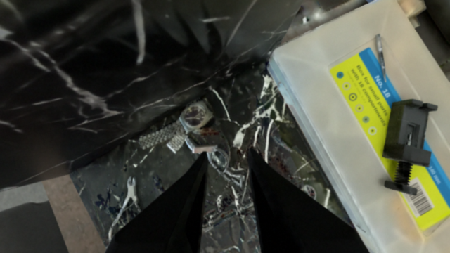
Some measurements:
The steel nippers seen at x=131, y=187 vs the steel watch seen at x=197, y=109, closer to tool tip? Reply in plain English. Answer: The steel watch is nearer.
Looking at the gripper, is the surface at x=275, y=112 off to its left or its right? Reply in plain English. Answer: Right, judging by the image.
Current distance from fingertips to the surface at x=69, y=213? Reply in plain English. Answer: Roughly 281 millimetres.
Which way to the surface at x=318, y=97 from the tool tip, left or right? Reply in plain English. Answer: Should be right.
